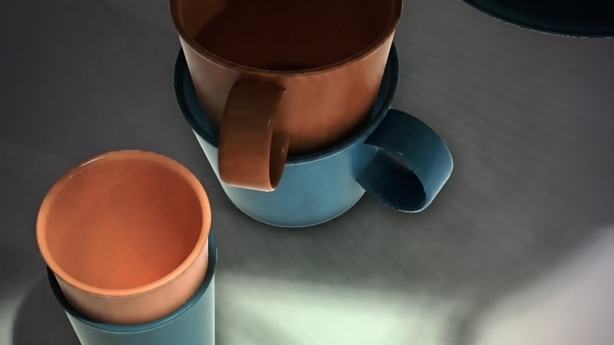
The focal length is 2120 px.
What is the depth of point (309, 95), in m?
0.521
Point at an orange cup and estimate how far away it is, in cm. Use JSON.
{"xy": [124, 213], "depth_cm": 51.8}
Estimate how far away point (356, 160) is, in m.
0.548
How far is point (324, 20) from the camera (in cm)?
56.6
